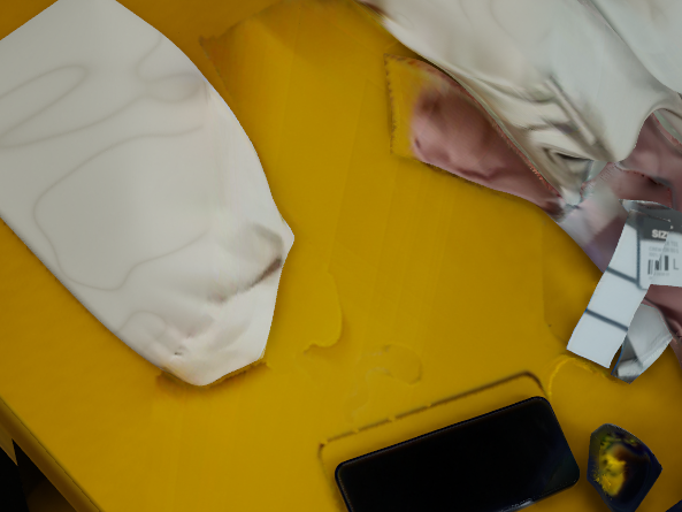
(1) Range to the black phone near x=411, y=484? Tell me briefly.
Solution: About 5.1 feet from the camera.
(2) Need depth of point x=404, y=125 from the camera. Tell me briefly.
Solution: About 5.5 feet from the camera.
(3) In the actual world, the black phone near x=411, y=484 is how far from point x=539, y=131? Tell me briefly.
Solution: Around 1.0 feet.
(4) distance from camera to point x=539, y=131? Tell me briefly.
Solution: Maybe 5.4 feet.
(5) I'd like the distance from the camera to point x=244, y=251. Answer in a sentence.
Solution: I'd estimate 5.3 feet.
